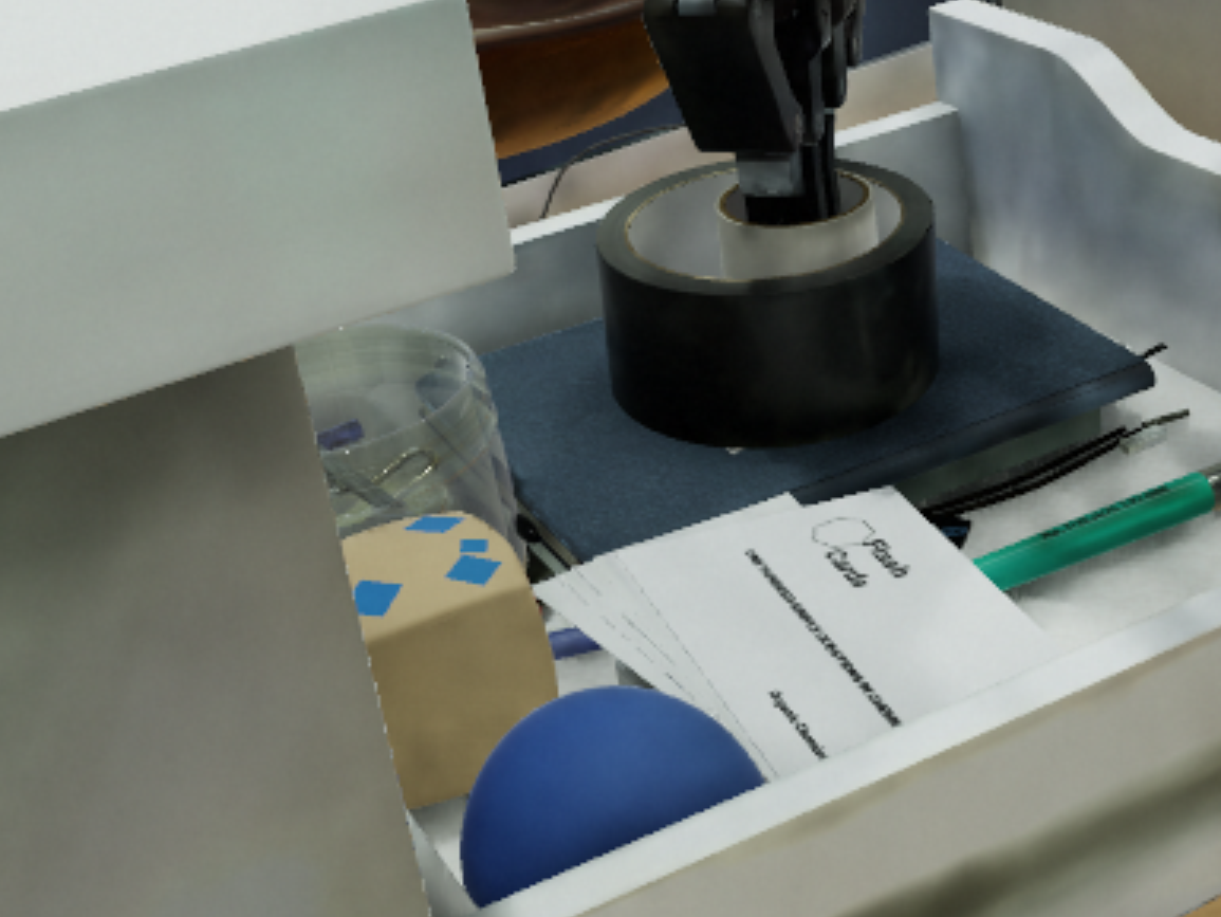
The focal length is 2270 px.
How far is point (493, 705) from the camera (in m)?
0.529
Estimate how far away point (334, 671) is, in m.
0.337
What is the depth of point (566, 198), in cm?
209.9
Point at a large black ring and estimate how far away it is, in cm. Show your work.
Pixel: (803, 350)
Edge pixels: (603, 311), (938, 295)
Size in the image = √((938 - 603)² + (311 - 295)²) = 335 px
Physical size ≈ 9.4 cm
Distance = focal length × physical size / size in the image = 2270 × 9.4 / 335 = 63.7 cm
